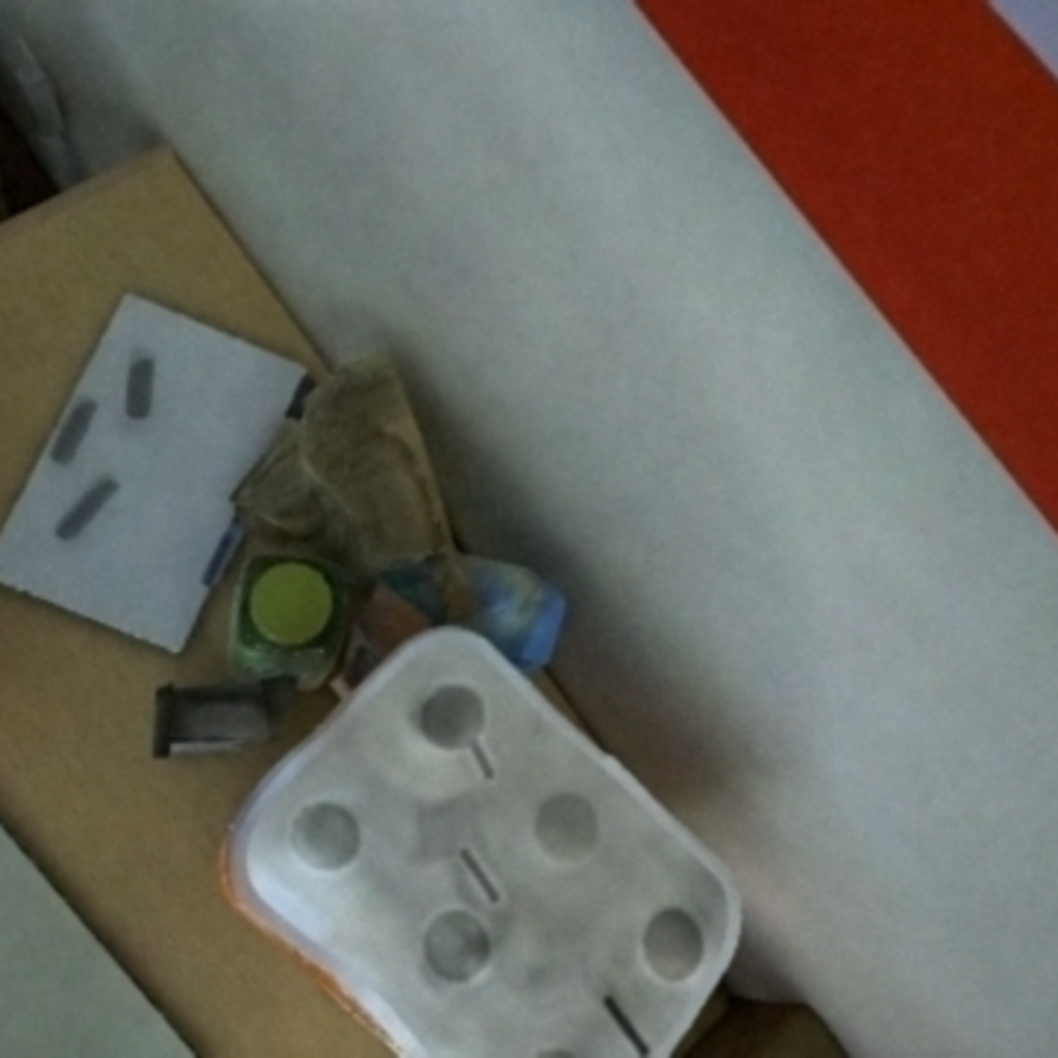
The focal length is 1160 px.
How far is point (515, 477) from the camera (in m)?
0.885
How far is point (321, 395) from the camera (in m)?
0.946
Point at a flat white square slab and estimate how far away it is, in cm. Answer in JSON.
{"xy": [160, 486], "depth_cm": 106.1}
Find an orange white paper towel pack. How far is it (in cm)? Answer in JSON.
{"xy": [412, 891], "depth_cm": 73.8}
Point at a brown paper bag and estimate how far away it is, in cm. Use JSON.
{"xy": [342, 468], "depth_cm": 91.5}
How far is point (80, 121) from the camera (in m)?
1.429
